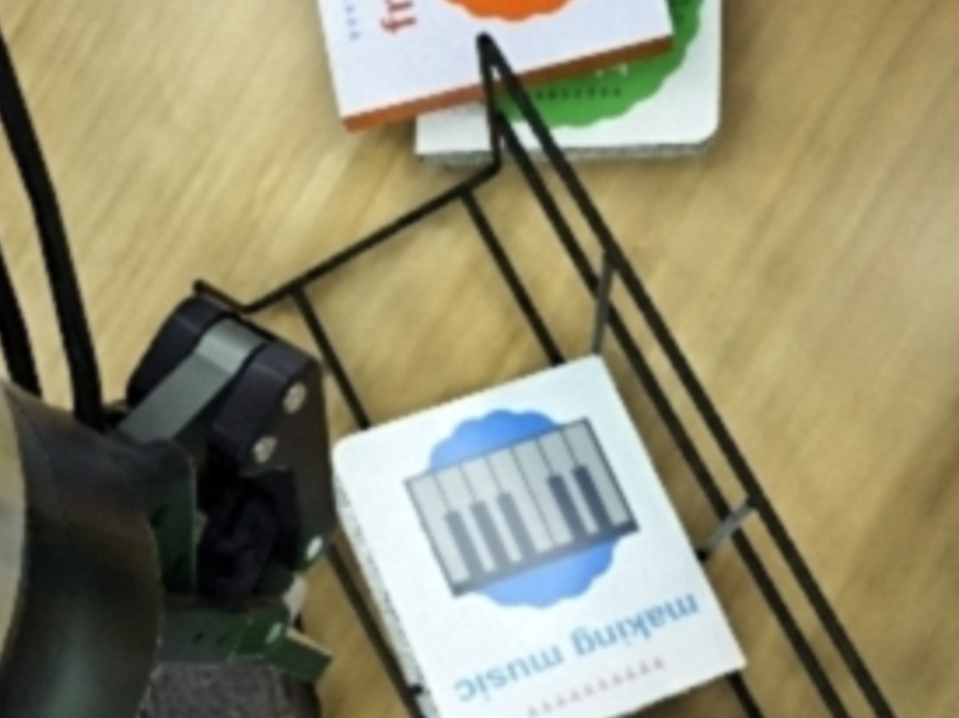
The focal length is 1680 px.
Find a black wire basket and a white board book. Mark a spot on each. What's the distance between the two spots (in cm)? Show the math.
Black wire basket: at (484, 54), depth ~ 42.0 cm
White board book: at (512, 642), depth ~ 45.7 cm
Difference in the image plane ~ 15.0 cm
Depth difference = 45.7 - 42.0 = 3.7 cm
Total distance = sqrt(difference in the image plane**2 + depth difference**2) = sqrt(15.0**2 + 3.7**2) = 15.4 cm
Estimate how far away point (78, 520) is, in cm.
22.4
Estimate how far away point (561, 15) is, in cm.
48.9
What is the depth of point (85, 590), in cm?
22.3
